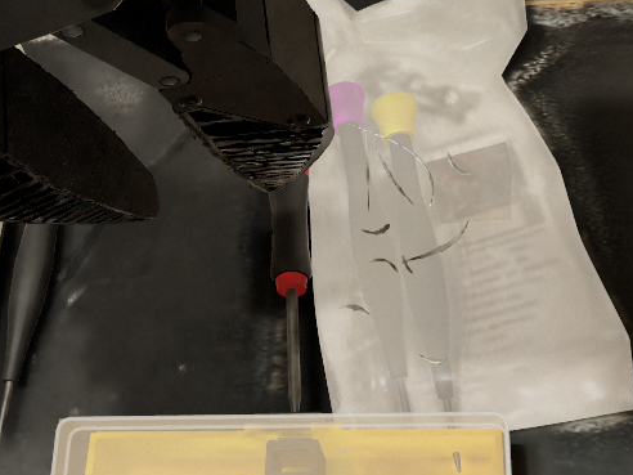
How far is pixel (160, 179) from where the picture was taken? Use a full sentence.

Pixel (160, 179) has a depth from the camera of 369 millimeters.

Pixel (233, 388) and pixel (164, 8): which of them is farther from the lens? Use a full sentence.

Of pixel (233, 388) and pixel (164, 8), the camera is farther from pixel (233, 388).

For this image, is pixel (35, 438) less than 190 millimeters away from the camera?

Nope

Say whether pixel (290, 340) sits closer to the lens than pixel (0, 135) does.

Nope

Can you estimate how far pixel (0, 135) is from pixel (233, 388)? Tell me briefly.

Straight-line distance, pixel (233, 388) to pixel (0, 135): 122 millimeters.

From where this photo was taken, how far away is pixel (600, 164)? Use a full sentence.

From where the picture was taken, pixel (600, 164) is about 350 millimeters away.

